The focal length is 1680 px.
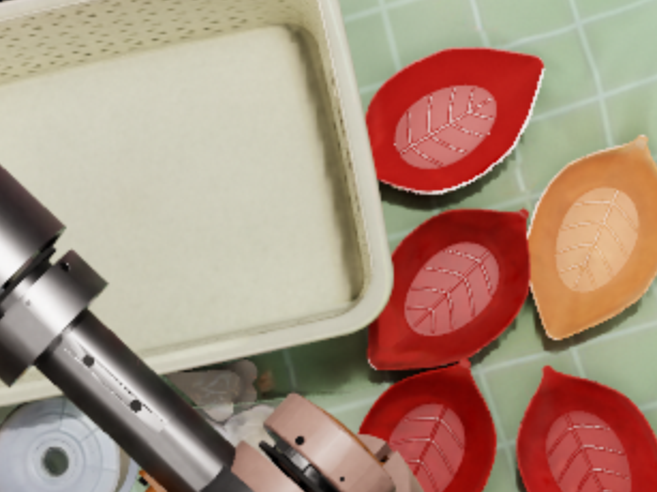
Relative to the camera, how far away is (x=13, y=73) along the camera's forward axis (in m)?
0.946

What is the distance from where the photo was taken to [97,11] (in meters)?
0.878

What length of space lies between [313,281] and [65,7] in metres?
0.206

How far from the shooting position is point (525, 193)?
0.934 metres

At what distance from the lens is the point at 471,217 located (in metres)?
0.914

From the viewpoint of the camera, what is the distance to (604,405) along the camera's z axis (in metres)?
0.908

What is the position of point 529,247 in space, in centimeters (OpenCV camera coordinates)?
(10.7, 0.1, 90.9)

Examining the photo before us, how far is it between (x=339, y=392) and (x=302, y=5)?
21.4cm

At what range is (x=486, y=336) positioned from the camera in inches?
35.79

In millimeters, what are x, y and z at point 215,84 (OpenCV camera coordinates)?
(-64, -92, 951)

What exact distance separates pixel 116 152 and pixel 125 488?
190mm

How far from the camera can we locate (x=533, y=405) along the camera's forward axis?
89.9cm

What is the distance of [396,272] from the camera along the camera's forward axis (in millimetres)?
922
